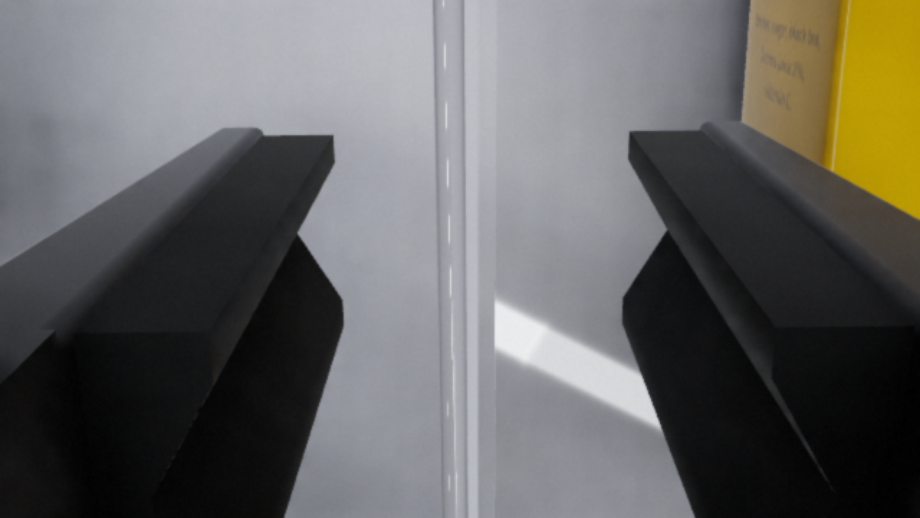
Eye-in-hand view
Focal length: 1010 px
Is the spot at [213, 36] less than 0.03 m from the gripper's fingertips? no
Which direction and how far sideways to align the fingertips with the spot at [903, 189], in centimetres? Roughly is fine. 5 cm right
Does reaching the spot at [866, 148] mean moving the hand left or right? right
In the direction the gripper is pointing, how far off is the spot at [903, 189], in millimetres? approximately 17 mm
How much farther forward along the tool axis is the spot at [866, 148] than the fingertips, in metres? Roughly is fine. approximately 0.02 m
